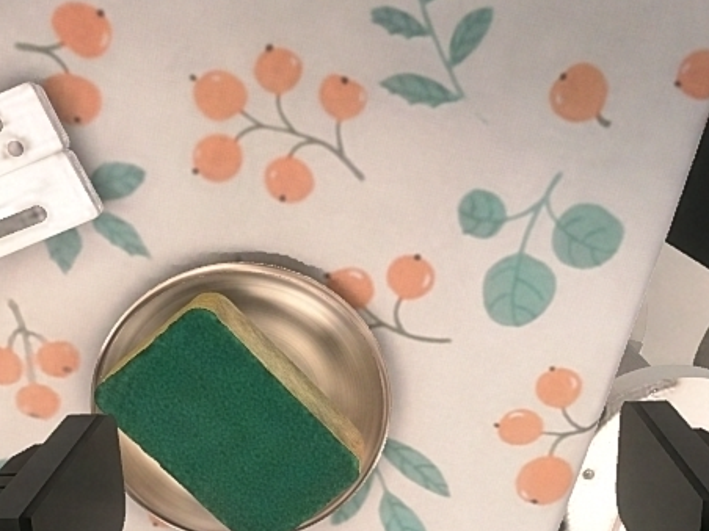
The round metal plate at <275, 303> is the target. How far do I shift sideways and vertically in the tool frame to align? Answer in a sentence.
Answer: Move the gripper 1.7 inches left and 1.6 inches down.
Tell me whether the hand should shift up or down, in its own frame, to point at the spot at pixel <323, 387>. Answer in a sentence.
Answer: In the gripper frame, pointing straight at the spot at pixel <323, 387> requires the gripper to move down.
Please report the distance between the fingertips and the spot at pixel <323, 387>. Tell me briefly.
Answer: About 9.9 inches from the spot at pixel <323, 387>.
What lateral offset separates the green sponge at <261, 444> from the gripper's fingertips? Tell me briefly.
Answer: 1.9 inches left or so.
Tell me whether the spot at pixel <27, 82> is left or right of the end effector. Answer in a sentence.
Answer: I'm going with left.
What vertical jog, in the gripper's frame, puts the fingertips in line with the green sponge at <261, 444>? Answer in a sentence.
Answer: I'd say 3.8 inches down.
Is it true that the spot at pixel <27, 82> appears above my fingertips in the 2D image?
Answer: Yes.
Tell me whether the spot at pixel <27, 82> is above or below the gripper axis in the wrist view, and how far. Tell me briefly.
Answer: Target offset 2.2 inches up.
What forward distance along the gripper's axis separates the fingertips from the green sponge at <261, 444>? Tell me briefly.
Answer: 8.1 inches forward.
